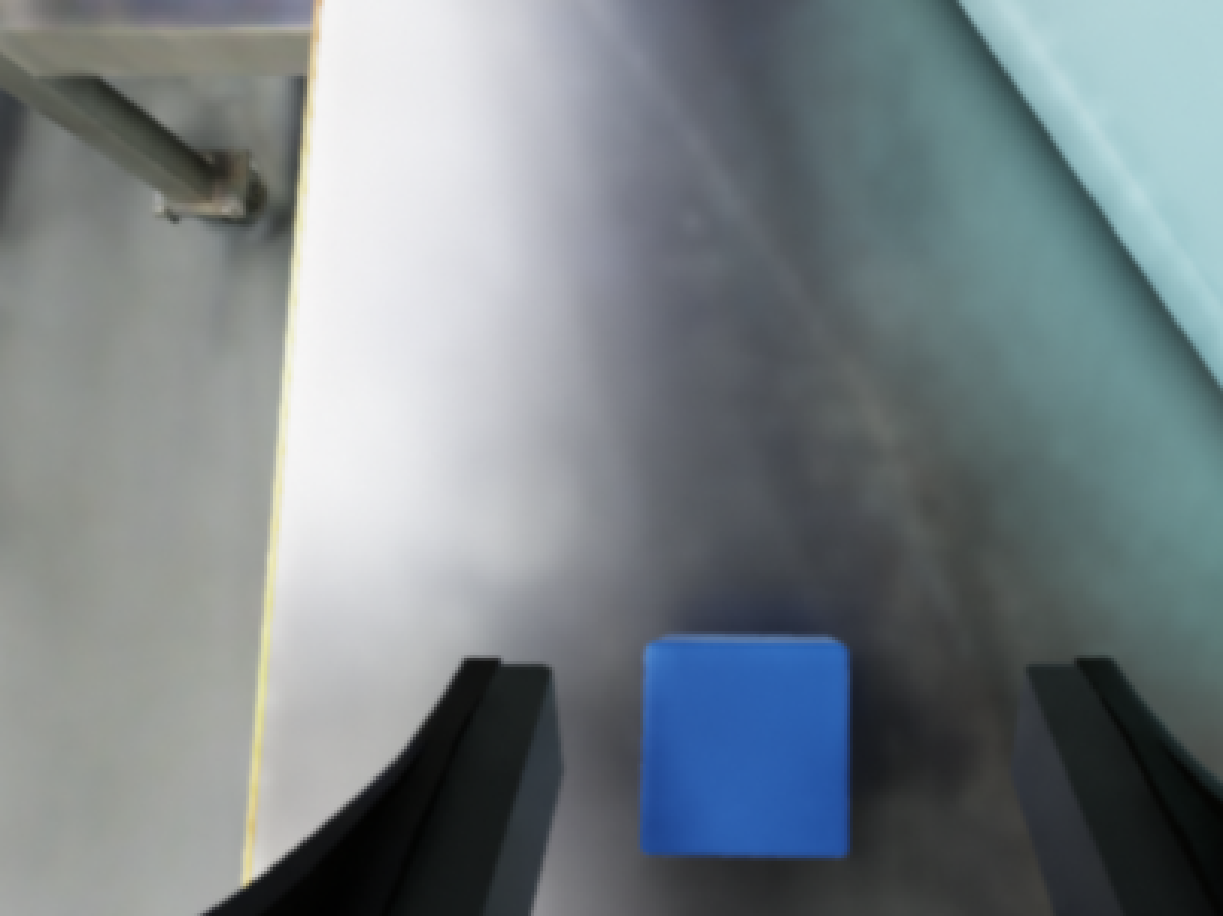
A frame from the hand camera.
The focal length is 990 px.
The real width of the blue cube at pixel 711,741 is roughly 3.4 centimeters.
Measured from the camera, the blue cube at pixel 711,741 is 16.1 centimeters away.
